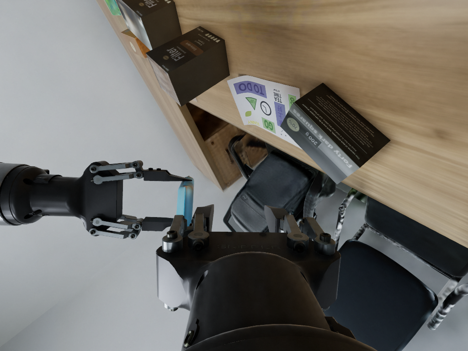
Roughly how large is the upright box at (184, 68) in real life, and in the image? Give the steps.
Physical span ≈ 17.0 cm
Edge pixels: (158, 82), (226, 48)
Span in the image = √((226 − 158)² + (82 − 48)²) = 76 px
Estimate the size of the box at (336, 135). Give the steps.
Physical span ≈ 12.8 cm
Edge pixels: (300, 97), (364, 163)
Span in the image = √((364 − 300)² + (163 − 97)²) = 92 px
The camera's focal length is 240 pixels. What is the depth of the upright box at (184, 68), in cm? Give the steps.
Depth = focal length × physical span / span in the image = 240 × 17.0 / 76 = 53.7 cm
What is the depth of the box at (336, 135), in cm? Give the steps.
Depth = focal length × physical span / span in the image = 240 × 12.8 / 92 = 33.4 cm
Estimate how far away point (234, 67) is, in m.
0.540
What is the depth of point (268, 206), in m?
0.216
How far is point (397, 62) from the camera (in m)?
0.266
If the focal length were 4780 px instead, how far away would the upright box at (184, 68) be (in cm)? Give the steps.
Depth = focal length × physical span / span in the image = 4780 × 17.0 / 76 = 1069.2 cm
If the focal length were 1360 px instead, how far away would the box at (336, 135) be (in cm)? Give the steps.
Depth = focal length × physical span / span in the image = 1360 × 12.8 / 92 = 189.2 cm
